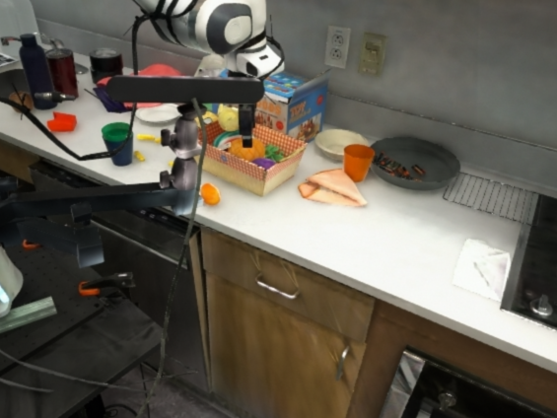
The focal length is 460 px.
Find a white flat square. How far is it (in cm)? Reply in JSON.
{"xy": [490, 275], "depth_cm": 95.5}
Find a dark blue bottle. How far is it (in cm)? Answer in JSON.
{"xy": [39, 63], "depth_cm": 141.3}
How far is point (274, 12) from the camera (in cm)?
141.0
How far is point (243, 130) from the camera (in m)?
0.98
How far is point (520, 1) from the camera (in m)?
1.08
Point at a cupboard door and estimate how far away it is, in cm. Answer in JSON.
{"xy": [306, 370], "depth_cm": 123.0}
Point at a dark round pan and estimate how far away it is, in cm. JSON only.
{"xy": [406, 152], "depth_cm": 137.1}
